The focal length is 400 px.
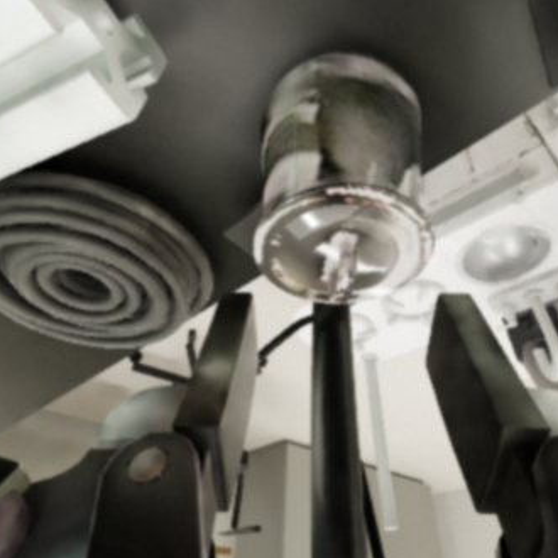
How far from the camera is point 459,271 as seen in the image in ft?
2.27

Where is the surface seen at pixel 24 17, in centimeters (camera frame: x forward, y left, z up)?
(9.2, 5.6, 5.8)

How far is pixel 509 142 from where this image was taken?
0.63 m

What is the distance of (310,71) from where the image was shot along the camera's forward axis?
133 mm

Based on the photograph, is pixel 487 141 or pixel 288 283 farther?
pixel 487 141

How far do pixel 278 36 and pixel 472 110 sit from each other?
8.1 centimetres

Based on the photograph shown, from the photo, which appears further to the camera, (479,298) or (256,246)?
(479,298)

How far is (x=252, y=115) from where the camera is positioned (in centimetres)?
16.3

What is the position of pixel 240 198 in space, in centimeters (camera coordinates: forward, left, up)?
(19.8, 1.8, 4.0)

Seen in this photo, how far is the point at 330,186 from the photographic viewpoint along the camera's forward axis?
0.329 feet

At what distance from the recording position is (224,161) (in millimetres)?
182

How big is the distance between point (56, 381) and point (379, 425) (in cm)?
65.6

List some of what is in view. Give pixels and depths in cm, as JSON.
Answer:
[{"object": "small pot lid", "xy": [359, 240], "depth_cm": 11.2}]

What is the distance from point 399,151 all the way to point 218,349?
8.2 centimetres

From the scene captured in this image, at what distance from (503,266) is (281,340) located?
2.208 ft

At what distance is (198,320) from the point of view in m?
1.73

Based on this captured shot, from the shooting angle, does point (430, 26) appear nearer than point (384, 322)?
Yes

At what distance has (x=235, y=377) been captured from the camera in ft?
0.23
